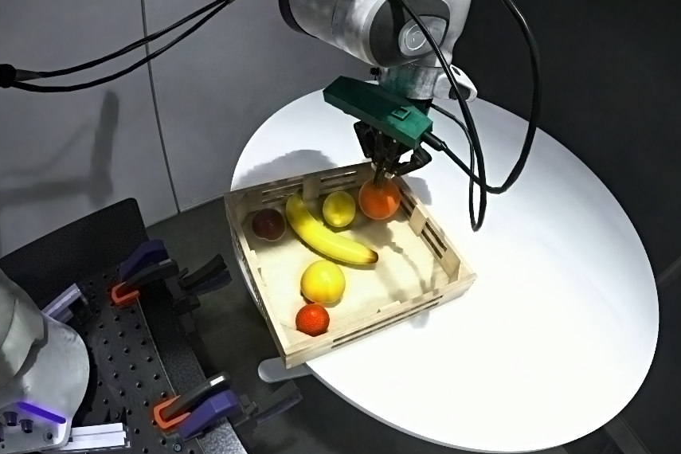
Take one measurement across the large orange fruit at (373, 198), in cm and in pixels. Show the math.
Physical size ≈ 6.9 cm
Edges: (358, 197), (400, 200)
Size in the image = √((400 − 358)² + (200 − 197)²) = 42 px
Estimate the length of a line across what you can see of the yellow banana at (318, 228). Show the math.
Physical size ≈ 15.3 cm
Edges: (287, 201), (361, 264)
Size in the image = √((361 − 287)² + (264 − 201)²) = 97 px
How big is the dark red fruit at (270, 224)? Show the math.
Physical size ≈ 5.3 cm
Edges: (250, 224), (285, 224)
Size in the image = 285 − 250 = 35 px
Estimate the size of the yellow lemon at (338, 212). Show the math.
Physical size ≈ 5.8 cm
Edges: (338, 191), (338, 227)
Size in the image = 227 − 191 = 36 px
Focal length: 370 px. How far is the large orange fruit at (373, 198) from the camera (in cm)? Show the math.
Distance from the camera = focal length × physical size / size in the image = 370 × 6.9 / 42 = 60.8 cm
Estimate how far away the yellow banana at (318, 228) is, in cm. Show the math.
Distance from the camera = focal length × physical size / size in the image = 370 × 15.3 / 97 = 58.4 cm
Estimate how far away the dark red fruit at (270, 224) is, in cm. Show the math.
Distance from the camera = focal length × physical size / size in the image = 370 × 5.3 / 35 = 56.0 cm
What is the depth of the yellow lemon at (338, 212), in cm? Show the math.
Distance from the camera = focal length × physical size / size in the image = 370 × 5.8 / 36 = 59.6 cm
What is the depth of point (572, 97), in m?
1.01
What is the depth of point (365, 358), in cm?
48.1
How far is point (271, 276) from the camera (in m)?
0.52
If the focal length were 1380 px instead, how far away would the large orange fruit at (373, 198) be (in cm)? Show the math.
Distance from the camera = focal length × physical size / size in the image = 1380 × 6.9 / 42 = 226.7 cm
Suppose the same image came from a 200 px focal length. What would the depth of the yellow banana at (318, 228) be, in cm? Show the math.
Distance from the camera = focal length × physical size / size in the image = 200 × 15.3 / 97 = 31.5 cm
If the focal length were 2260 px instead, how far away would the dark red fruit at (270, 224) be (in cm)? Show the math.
Distance from the camera = focal length × physical size / size in the image = 2260 × 5.3 / 35 = 342.2 cm
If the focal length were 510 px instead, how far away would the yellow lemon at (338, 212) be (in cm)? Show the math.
Distance from the camera = focal length × physical size / size in the image = 510 × 5.8 / 36 = 82.2 cm
